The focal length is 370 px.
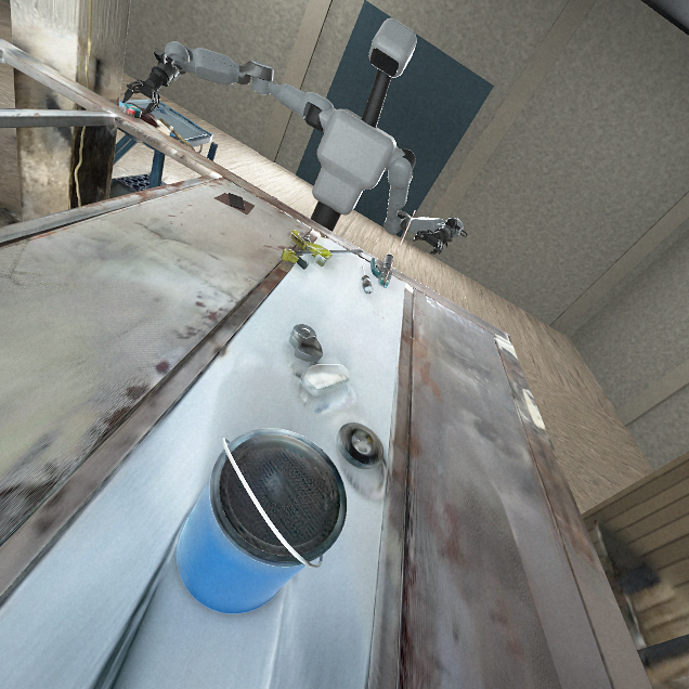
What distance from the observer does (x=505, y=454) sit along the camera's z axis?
0.982 m

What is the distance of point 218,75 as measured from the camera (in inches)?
62.86

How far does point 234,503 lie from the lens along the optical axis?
1.256 ft

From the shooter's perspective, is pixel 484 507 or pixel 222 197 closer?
pixel 484 507

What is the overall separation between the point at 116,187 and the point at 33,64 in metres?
1.214

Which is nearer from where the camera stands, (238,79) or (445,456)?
(445,456)

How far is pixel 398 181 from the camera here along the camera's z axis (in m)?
1.666

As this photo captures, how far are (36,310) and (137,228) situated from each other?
1.286 ft

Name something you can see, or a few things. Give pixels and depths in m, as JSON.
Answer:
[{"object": "rusty steel frame bar", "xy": [154, 140], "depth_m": 1.445}, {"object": "blue paint can", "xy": [220, 572], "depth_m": 0.394}, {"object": "yellow green bar clamp", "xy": [320, 258], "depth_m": 1.254}]

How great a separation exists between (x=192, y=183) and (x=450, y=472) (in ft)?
4.103

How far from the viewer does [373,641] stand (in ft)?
1.663

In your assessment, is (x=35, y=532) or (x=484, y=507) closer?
(x=35, y=532)

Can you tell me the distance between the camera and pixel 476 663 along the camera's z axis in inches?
21.65

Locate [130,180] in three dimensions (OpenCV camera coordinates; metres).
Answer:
(-1.520, -1.167, 2.615)

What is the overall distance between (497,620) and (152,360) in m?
0.756

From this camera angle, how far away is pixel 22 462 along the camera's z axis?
0.471 m

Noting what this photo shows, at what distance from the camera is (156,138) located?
1441 millimetres

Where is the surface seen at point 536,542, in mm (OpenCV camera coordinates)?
(419, 431, 798)
